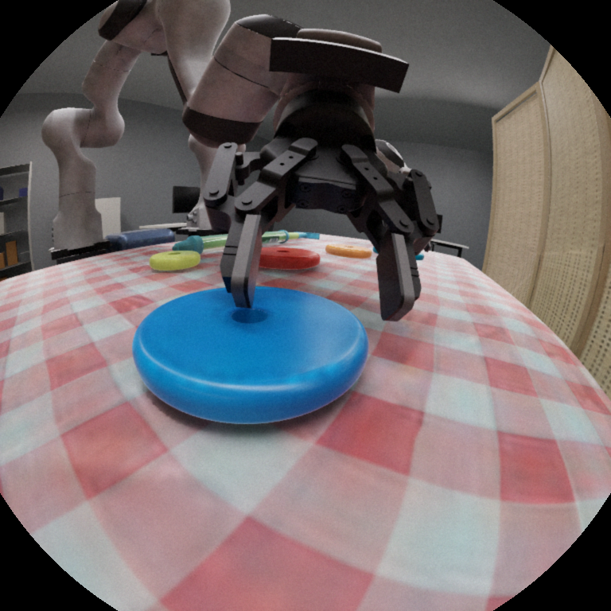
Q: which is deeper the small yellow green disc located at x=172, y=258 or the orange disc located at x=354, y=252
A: The orange disc.
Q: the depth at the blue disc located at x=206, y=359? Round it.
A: 7 cm.
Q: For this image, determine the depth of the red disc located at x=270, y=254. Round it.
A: 28 cm.
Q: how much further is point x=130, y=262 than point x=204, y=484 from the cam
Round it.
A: 26 cm.
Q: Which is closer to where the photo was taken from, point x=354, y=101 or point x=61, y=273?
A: Point x=354, y=101.
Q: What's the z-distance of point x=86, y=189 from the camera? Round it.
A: 39 cm.
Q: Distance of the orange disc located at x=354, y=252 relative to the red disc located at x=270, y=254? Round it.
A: 18 cm.
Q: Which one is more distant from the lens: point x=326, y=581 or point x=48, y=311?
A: Point x=48, y=311.
